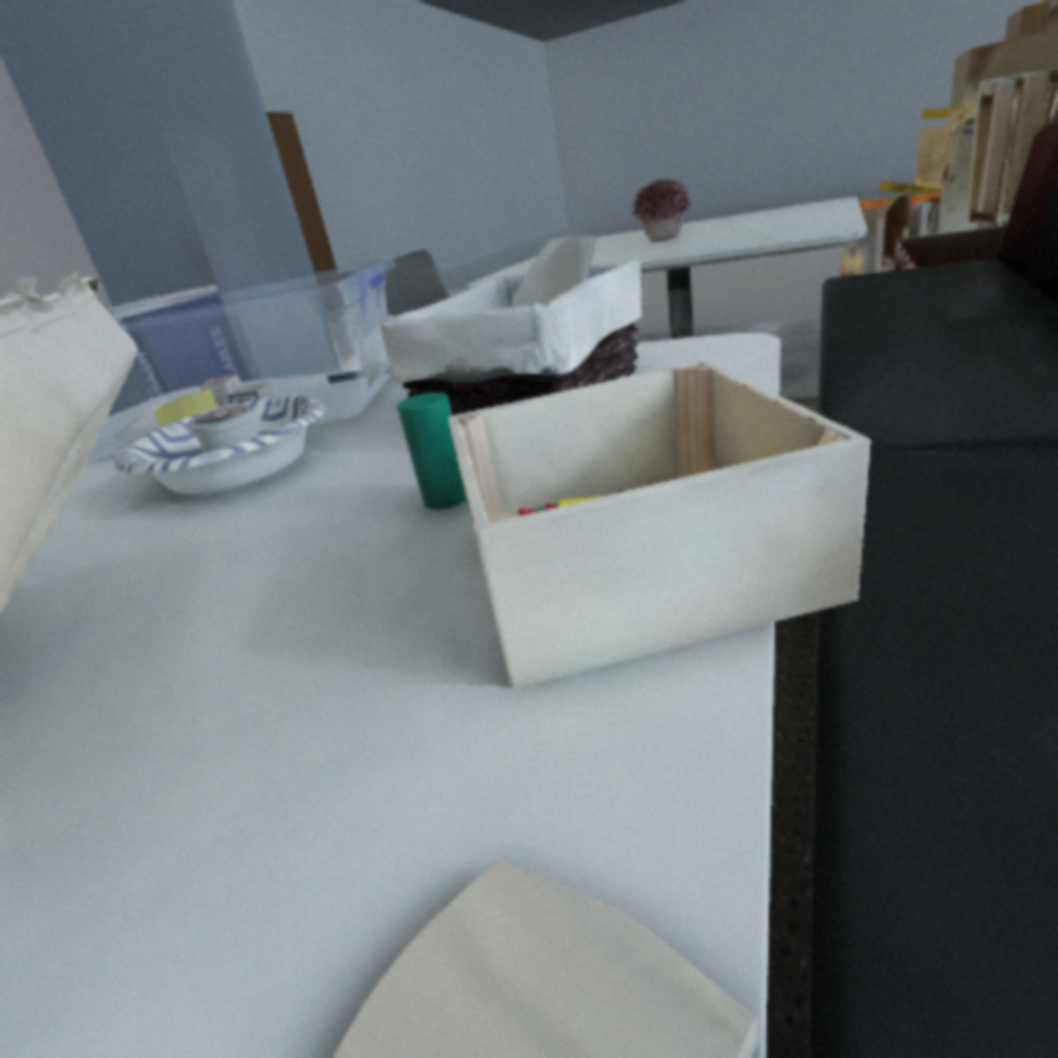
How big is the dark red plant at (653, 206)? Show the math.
Real size ≈ 11.7 cm
Edges: (634, 199), (681, 217)
Size in the image = √((681 - 634)² + (217 - 199)²) = 50 px
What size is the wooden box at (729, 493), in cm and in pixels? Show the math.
Real size ≈ 13.0 cm
Edges: (479, 553), (867, 461)
Size in the image = √((867 - 479)² + (553 - 461)²) = 399 px
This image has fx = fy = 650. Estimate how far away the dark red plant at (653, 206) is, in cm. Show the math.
Distance = focal length × real size / size in the image = 650 × 11.7 / 50 = 152.1 cm
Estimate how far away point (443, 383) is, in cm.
47.0
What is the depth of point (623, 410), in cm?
32.5
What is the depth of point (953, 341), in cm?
130.5
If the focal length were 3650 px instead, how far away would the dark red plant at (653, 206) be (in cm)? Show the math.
Distance = focal length × real size / size in the image = 3650 × 11.7 / 50 = 854.1 cm
